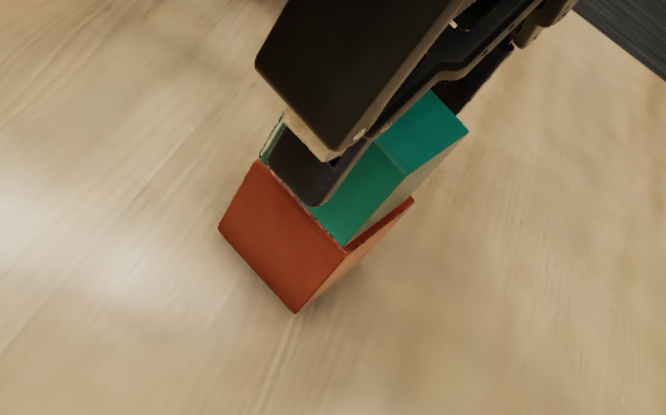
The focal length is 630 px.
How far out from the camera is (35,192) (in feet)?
0.801

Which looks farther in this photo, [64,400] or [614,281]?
[614,281]

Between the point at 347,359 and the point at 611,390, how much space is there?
159 millimetres

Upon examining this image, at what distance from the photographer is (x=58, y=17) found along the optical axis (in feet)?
0.985

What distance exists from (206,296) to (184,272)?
1.3 centimetres

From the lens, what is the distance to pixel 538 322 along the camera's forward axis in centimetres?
32.7

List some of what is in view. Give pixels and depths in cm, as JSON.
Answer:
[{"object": "red-orange block", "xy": [254, 234], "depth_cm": 25.4}]

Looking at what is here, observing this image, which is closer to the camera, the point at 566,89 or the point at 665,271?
the point at 665,271

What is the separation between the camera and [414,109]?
217 mm

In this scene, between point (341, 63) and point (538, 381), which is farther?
point (538, 381)

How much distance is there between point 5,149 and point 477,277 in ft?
0.727

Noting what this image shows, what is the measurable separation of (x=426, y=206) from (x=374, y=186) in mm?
141

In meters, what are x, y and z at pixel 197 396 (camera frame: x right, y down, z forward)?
(-0.048, 0.068, 0.225)

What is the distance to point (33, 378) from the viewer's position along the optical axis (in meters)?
0.206

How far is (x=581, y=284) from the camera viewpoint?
0.362 meters

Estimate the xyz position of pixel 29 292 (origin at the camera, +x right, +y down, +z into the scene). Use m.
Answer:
(-0.103, 0.029, 0.221)

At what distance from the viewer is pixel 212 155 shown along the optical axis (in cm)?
29.3

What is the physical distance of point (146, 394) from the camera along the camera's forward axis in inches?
8.57
